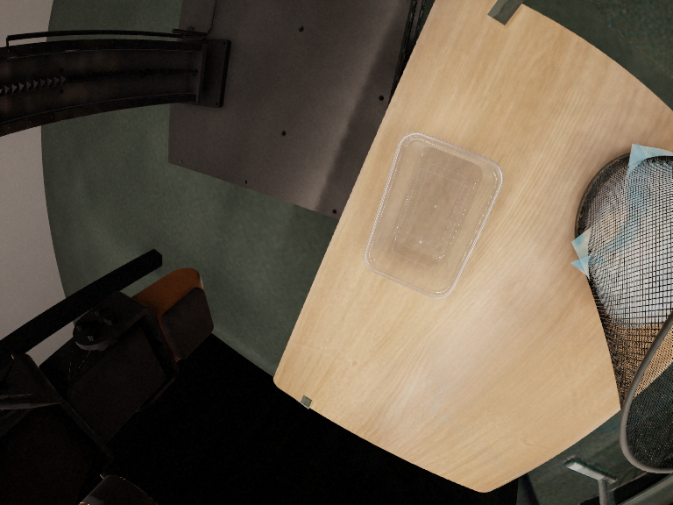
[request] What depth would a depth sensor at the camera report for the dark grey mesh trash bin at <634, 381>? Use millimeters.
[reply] 111
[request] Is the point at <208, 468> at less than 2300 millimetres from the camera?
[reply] Yes
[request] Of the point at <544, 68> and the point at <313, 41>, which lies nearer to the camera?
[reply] point at <544, 68>
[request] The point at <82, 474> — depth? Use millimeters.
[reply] 63
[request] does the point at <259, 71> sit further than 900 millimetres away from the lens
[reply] No
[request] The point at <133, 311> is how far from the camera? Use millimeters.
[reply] 88
